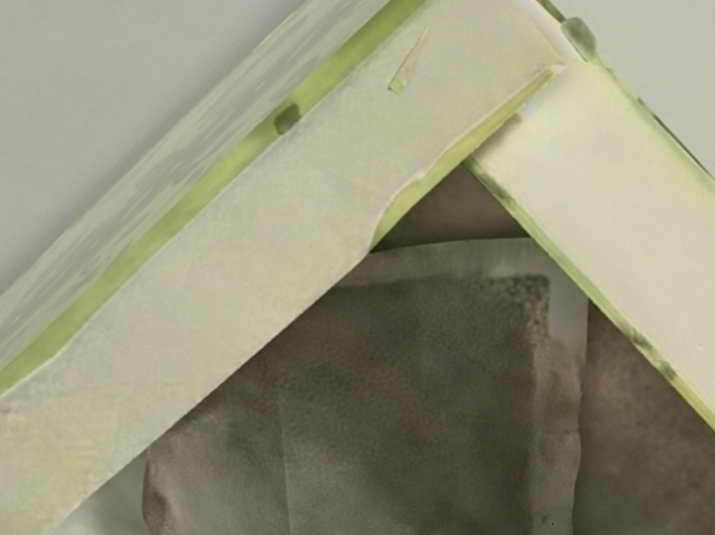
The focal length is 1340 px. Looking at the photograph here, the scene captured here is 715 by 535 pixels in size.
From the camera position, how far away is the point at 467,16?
155mm

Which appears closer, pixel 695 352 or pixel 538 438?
pixel 695 352

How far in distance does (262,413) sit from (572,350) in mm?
51

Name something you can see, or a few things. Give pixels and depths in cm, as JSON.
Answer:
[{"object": "tea box", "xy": [294, 202], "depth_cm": 15.8}]

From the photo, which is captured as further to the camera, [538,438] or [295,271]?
[538,438]

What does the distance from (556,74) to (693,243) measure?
29 mm

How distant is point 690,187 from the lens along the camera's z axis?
16.4 cm

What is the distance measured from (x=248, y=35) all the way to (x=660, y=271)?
13.4 centimetres

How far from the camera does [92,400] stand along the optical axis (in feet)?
0.534

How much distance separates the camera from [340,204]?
6.17 inches

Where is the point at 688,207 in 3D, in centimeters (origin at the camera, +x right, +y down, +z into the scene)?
(4.0, -0.7, 16.5)

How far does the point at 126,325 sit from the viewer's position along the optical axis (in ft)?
0.531

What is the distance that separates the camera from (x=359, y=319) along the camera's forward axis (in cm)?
21.2

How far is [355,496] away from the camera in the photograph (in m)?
0.218

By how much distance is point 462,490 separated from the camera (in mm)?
219

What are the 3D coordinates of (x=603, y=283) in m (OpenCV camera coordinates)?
(0.030, 0.002, 0.163)

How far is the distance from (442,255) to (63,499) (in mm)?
75
